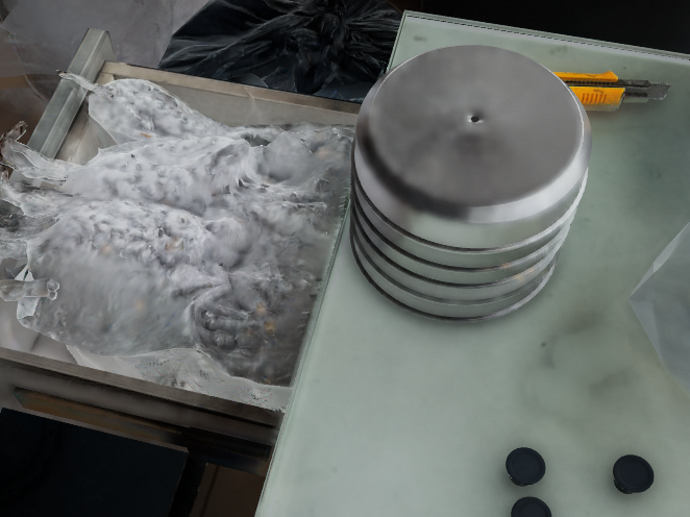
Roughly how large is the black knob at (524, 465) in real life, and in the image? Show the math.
True size ≈ 2.5 cm
Edges: (507, 472), (543, 459)
Apparent size = √((543 - 507)² + (472 - 459)²) = 38 px
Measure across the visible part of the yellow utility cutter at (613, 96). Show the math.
True size ≈ 3.2 cm
Edges: (612, 72), (614, 110)
Apparent size = √((614 - 612)² + (110 - 72)²) = 38 px
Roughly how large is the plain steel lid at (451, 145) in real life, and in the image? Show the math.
True size ≈ 14.7 cm
Edges: (356, 126), (587, 172)
Apparent size = √((587 - 356)² + (172 - 126)²) = 236 px
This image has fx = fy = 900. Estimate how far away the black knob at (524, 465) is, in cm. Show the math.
Depth = focal length × true size / apparent size = 900 × 2.5 / 38 = 59.2 cm
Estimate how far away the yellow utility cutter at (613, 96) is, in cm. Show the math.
Depth = focal length × true size / apparent size = 900 × 3.2 / 38 = 75.8 cm
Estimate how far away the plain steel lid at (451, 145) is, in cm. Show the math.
Depth = focal length × true size / apparent size = 900 × 14.7 / 236 = 56.1 cm
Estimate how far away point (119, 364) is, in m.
0.765
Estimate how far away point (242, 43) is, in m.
1.215
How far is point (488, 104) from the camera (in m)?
0.575
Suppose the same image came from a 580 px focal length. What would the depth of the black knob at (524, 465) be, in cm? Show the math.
Depth = focal length × true size / apparent size = 580 × 2.5 / 38 = 38.2 cm
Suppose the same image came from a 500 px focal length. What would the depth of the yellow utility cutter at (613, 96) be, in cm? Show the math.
Depth = focal length × true size / apparent size = 500 × 3.2 / 38 = 42.1 cm
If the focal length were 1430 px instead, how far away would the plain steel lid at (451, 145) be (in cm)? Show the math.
Depth = focal length × true size / apparent size = 1430 × 14.7 / 236 = 89.1 cm
